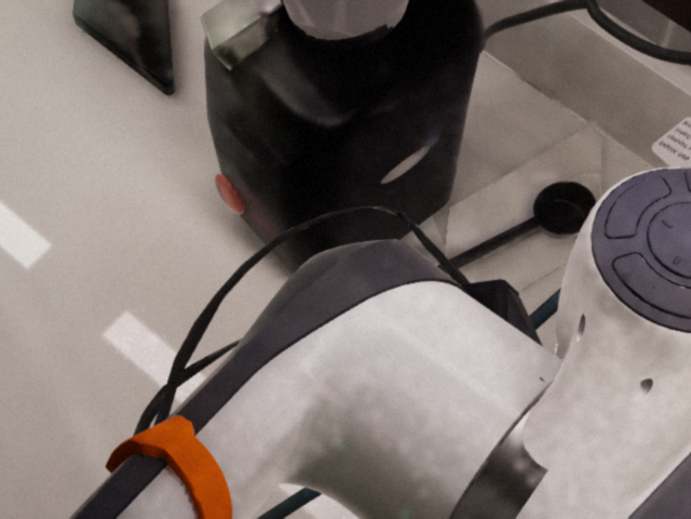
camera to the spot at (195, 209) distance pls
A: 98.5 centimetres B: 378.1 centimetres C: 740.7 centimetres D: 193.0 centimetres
A
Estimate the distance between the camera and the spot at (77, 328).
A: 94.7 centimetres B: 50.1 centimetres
A
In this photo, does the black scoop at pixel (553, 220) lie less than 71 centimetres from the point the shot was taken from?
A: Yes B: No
B
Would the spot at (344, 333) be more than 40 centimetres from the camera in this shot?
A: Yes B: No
A
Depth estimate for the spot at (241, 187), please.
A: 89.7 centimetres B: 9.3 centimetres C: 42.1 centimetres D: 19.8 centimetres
A
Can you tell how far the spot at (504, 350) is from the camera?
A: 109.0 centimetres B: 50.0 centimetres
B
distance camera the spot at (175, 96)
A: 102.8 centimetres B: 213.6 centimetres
A
